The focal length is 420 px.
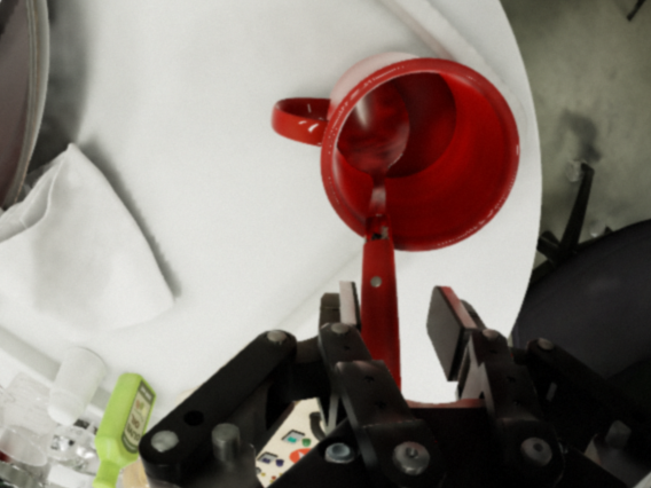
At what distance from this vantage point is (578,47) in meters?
0.858

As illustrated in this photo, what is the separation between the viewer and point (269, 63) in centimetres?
22.4

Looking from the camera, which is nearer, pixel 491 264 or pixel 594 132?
pixel 491 264

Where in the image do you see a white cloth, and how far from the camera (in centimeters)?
(84,270), 26.2 centimeters

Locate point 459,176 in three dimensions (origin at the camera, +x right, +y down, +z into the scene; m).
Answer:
(0.074, -0.038, 0.225)

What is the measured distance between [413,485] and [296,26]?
224 mm

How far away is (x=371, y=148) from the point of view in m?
0.225

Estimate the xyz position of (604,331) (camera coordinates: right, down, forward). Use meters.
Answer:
(0.588, 0.170, 0.734)

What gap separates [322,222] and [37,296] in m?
0.195

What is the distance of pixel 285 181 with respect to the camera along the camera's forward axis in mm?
264

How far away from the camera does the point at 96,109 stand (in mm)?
231

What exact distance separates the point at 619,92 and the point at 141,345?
1.238 m

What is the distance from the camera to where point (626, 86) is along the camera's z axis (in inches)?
35.41

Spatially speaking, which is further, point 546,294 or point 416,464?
point 546,294

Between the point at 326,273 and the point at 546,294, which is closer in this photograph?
the point at 326,273

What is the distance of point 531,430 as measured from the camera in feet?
0.238

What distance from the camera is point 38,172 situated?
231mm

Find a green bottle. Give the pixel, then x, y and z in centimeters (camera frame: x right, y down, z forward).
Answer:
(128, 403), at (-17.6, 14.2, 32.9)

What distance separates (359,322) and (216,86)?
0.560ft
